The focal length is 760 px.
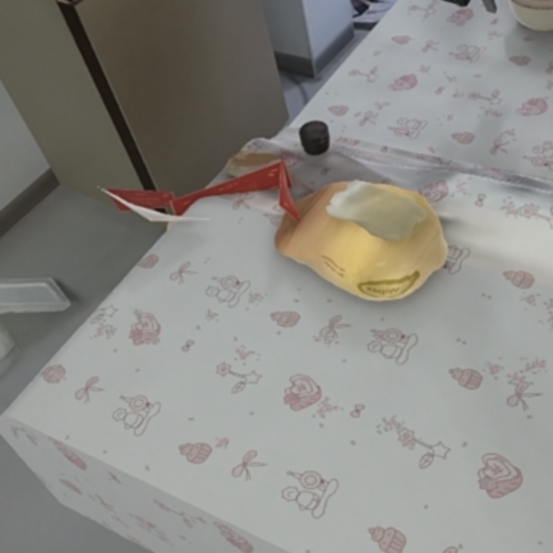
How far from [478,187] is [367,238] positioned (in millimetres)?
161

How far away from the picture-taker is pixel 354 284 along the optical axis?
0.765 m

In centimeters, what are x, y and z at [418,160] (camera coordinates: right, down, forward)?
(19.1, -15.6, 101.1)

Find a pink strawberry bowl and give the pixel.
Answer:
(545, 23)

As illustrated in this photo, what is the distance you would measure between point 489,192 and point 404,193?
102 millimetres

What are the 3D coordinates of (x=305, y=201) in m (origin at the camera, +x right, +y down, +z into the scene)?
(0.035, -0.087, 0.877)

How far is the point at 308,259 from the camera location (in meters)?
0.805

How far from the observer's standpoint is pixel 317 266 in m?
0.803

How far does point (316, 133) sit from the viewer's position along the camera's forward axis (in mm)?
937

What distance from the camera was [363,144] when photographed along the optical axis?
105.1cm

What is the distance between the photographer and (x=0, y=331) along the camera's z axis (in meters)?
1.861

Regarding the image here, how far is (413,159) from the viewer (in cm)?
101.5

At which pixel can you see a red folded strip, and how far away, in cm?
[261, 176], 92.3 cm

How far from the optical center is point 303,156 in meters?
0.966
